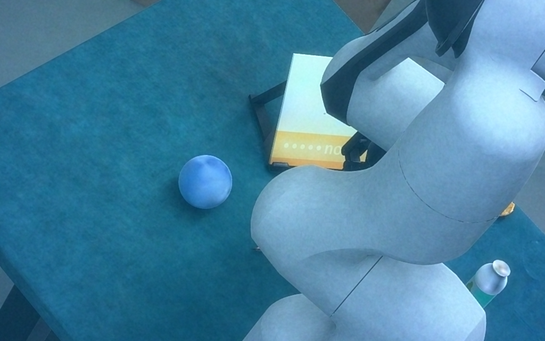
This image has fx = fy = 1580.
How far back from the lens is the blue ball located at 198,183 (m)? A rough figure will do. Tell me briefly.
Approximately 1.9 meters.

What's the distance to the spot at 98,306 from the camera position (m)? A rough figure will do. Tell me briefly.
Its depth is about 1.8 meters.

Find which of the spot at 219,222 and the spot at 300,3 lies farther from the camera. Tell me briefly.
The farther one is the spot at 300,3.

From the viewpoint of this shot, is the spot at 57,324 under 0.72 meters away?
nope

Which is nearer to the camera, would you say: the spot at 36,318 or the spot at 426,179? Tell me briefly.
It looks like the spot at 426,179 is nearer.

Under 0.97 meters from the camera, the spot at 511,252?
nope

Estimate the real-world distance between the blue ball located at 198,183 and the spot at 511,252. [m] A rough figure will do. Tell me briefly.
My estimate is 0.5 meters.

